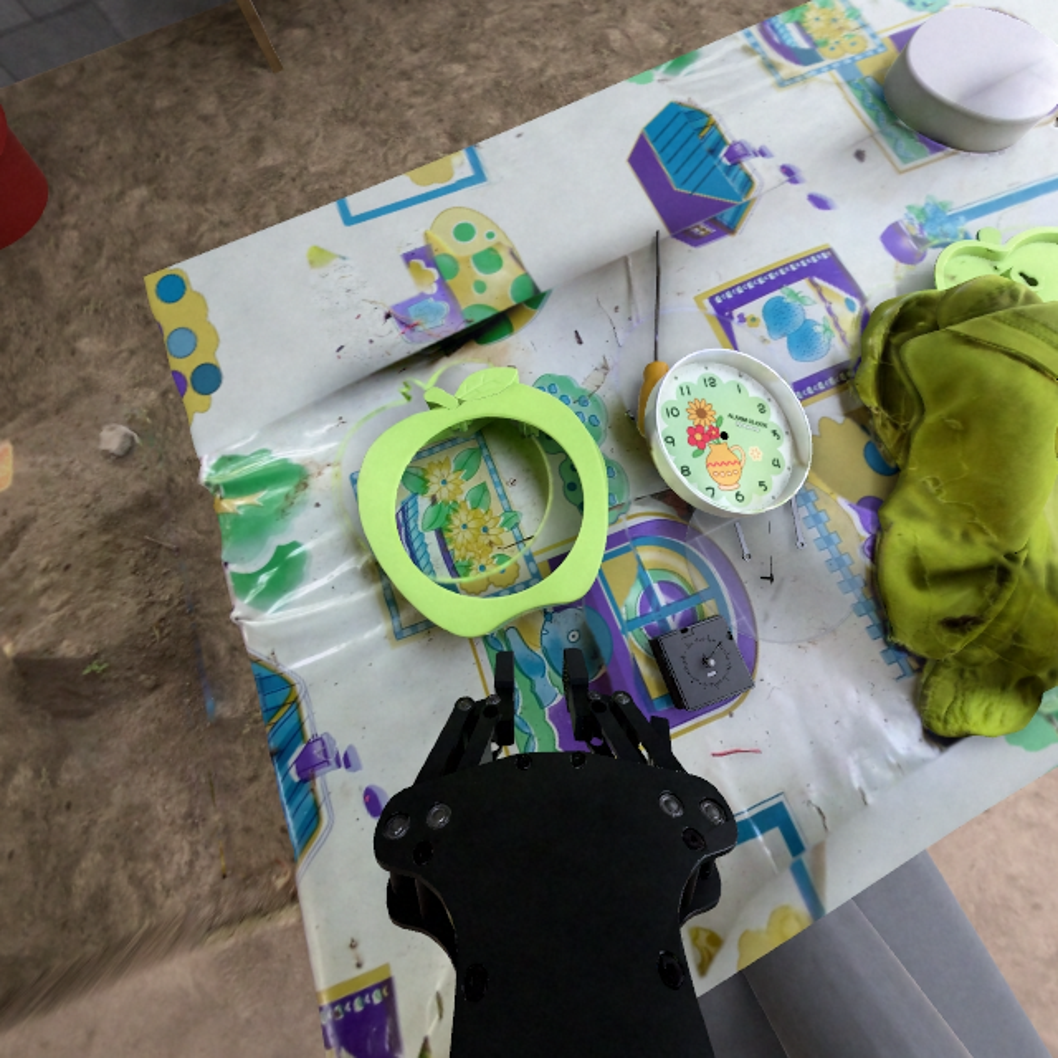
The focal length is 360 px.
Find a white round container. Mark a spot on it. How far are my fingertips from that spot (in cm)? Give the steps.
Where the fingertips would meet: at (539, 670), depth ~ 15.8 cm
White round container: at (929, 86), depth ~ 29.2 cm
Ahead = object depth - fingertip depth = 29.2 - 15.8 = 13.4 cm
Right of the fingertips ~ 32.2 cm
Down from the fingertips ~ -42.1 cm
Straight-line distance = sqrt(ahead**2 + right**2 + down**2) = sqrt(13.4**2 + 32.2**2 + (-42.1)**2) = 54.7 cm
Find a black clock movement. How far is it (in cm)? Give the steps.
Pixel: (700, 675)
Opposite edges: (663, 678), (738, 648)
Apparent span = sqrt((738 - 663)**2 + (678 - 648)**2) = 81 px
Real span ~ 5.2 cm
Distance = focal length * real span / apparent span = 360 * 5.2 / 81 = 23.1 cm
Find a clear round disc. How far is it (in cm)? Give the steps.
Pixel: (719, 581)
Opposite edges: (696, 588), (864, 547)
Apparent span = sqrt((864 - 696)**2 + (588 - 547)**2) = 173 px
Real span ~ 12.1 cm
Distance = focal length * real span / apparent span = 360 * 12.1 / 173 = 25.2 cm
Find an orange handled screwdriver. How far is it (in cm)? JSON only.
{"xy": [650, 371], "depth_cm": 26.6}
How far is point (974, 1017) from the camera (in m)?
0.47
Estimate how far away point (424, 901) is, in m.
0.09
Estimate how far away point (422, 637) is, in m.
0.25
